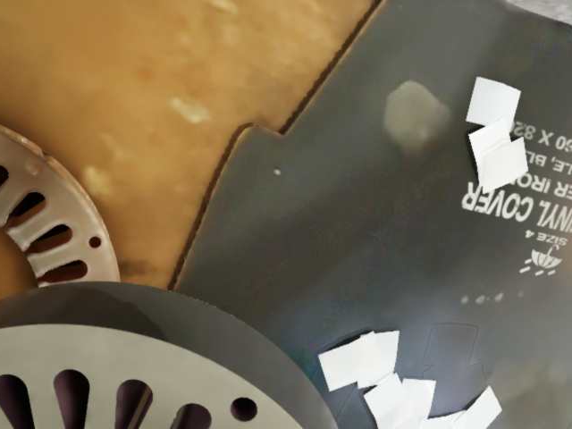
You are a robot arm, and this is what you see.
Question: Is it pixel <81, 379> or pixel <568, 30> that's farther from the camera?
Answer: pixel <568, 30>

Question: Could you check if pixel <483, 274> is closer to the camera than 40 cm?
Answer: yes

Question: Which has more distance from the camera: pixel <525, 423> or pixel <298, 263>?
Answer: pixel <525, 423>

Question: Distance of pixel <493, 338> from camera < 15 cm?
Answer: no

